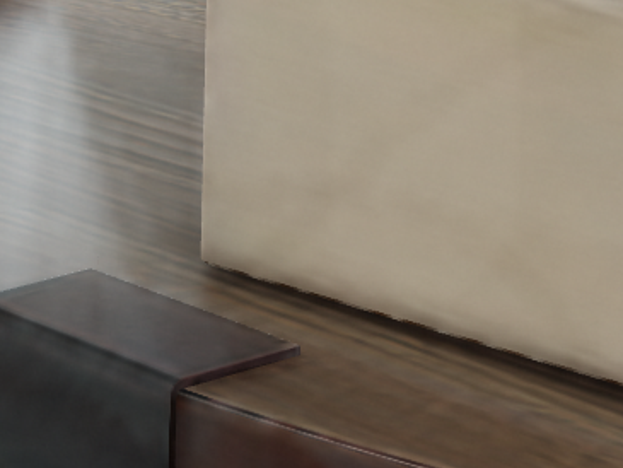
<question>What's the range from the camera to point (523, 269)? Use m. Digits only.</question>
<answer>0.549</answer>
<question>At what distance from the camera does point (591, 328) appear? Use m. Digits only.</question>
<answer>0.543</answer>
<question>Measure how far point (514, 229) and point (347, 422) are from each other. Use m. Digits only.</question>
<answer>0.046</answer>
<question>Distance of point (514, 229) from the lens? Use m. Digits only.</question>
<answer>0.548</answer>
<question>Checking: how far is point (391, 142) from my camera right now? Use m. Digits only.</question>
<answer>0.561</answer>
